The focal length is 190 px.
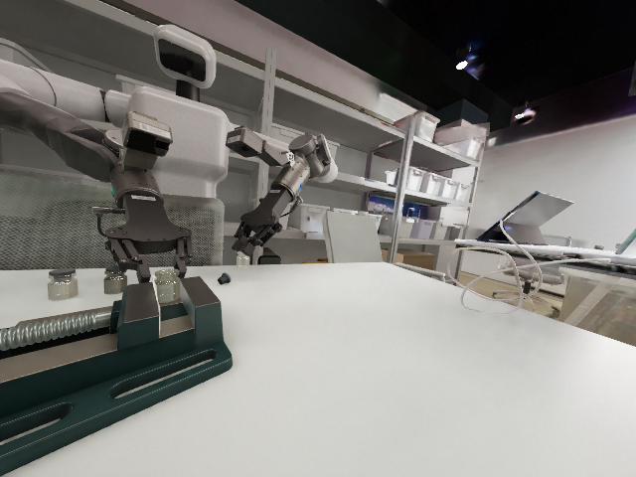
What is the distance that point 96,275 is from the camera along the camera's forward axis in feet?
0.98

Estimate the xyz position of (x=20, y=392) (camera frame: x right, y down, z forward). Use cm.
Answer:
(-15.7, 8.1, 10.0)

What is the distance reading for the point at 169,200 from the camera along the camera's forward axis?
43.8 centimetres

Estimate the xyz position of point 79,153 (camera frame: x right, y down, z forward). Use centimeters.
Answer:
(-36.5, -13.0, 29.0)

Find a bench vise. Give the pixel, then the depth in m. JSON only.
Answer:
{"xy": [81, 365], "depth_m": 0.115}

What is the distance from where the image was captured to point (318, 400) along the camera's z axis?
0.432 ft

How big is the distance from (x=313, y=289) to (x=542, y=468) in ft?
0.87

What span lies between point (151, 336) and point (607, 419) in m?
0.34

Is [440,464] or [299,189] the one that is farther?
[299,189]

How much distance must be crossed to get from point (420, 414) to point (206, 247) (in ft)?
1.46

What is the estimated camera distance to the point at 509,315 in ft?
1.01

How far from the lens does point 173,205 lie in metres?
0.44

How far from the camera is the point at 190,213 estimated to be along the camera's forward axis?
43.8 cm

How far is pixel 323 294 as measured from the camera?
1.032 ft

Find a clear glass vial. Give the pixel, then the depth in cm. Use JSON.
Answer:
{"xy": [63, 289], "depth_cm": 22.1}

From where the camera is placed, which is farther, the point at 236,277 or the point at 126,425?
the point at 236,277

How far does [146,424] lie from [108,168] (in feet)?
1.21

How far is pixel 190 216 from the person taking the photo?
43.6cm

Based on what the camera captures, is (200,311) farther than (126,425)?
Yes
